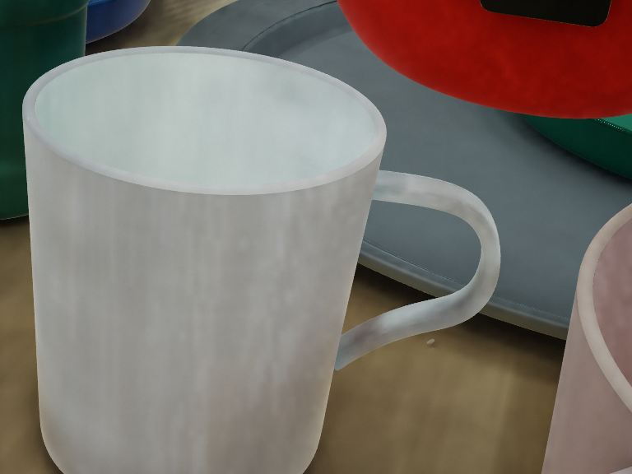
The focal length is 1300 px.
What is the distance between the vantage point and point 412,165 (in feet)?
1.45

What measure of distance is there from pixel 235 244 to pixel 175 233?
0.037 feet

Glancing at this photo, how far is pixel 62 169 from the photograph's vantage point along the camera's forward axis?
23.9 cm

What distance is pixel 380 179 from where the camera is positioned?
0.27 metres

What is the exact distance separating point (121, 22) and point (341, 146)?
257 millimetres

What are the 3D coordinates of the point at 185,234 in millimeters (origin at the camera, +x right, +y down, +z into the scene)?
(-24, 0, 235)

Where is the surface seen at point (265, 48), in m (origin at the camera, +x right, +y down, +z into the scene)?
(-0.020, -0.075, 0.515)

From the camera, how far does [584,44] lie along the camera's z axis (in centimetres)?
23.1

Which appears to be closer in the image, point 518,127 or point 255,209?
point 255,209

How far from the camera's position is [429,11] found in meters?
0.24

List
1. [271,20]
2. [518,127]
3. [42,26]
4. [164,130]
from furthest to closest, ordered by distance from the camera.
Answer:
[271,20] → [518,127] → [42,26] → [164,130]

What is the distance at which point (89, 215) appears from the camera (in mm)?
240

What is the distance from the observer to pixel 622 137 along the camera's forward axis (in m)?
0.44

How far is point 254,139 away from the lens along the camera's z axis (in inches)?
11.76

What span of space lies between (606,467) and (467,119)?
31.0 centimetres

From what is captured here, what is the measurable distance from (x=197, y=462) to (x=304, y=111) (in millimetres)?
81

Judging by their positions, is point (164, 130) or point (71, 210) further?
point (164, 130)

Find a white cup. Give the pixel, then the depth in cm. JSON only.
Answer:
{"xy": [206, 291], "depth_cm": 24.2}
